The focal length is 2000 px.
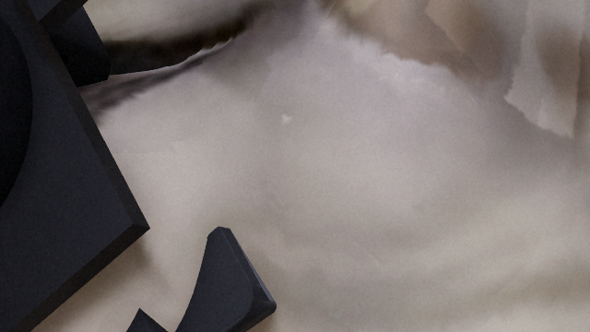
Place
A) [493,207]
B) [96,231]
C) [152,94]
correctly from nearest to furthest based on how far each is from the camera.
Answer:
[96,231], [152,94], [493,207]

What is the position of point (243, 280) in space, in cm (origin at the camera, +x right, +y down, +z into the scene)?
(-1.0, 2.3, 40.8)

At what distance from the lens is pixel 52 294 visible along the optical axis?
398 mm

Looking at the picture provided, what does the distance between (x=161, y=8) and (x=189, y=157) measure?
5.6 cm

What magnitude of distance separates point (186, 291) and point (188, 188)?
21 mm

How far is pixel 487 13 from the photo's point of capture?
466mm

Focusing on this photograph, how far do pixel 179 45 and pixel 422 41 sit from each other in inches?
2.18

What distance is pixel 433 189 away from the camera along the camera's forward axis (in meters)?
0.458

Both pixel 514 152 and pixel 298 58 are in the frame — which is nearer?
pixel 298 58

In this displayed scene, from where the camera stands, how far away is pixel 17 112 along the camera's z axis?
404 mm

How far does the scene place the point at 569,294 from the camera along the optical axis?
1.531ft

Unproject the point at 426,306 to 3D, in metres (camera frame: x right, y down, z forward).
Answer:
(0.030, 0.032, 0.458)

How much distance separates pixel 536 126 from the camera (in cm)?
47.8

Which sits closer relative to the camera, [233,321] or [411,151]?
[233,321]

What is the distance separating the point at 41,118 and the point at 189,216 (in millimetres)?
37

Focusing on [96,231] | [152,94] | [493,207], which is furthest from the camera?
[493,207]

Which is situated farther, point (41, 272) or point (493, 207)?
point (493, 207)

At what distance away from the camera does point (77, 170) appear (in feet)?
1.310

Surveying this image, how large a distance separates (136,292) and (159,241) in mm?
12

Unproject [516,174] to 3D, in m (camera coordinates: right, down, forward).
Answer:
(0.052, 0.002, 0.472)

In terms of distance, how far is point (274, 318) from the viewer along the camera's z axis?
0.426 metres

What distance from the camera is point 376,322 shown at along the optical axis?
450 mm
